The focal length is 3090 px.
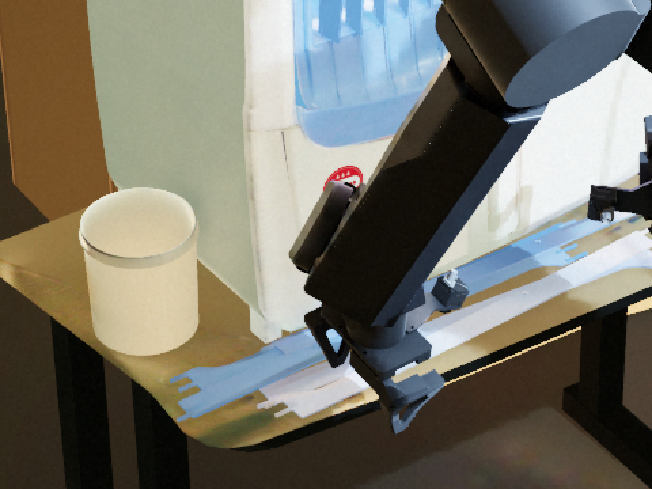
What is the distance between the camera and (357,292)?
259.8cm

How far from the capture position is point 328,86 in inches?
116.59

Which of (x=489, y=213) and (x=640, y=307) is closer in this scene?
(x=489, y=213)

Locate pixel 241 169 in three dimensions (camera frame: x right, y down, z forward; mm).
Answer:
(-83, -74, 3016)

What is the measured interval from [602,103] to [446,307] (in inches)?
12.83

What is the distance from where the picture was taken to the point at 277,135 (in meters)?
2.973

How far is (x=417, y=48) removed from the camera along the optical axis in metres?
2.998

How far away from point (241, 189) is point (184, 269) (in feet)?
0.368

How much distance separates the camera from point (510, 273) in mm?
3219

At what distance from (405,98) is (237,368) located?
0.332 metres

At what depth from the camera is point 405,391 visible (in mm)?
2968

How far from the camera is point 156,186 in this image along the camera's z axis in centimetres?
320.9

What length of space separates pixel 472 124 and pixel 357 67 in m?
0.589

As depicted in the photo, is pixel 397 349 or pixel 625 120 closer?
pixel 397 349

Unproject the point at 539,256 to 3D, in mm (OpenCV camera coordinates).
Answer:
(225, 12, 3243)

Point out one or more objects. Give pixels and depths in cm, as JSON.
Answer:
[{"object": "small white bucket", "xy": [121, 232], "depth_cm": 316.4}, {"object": "blue strip", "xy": [209, 400], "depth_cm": 306.5}]

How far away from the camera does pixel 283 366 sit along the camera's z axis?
310.5cm

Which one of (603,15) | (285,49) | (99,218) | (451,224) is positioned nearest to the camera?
(603,15)
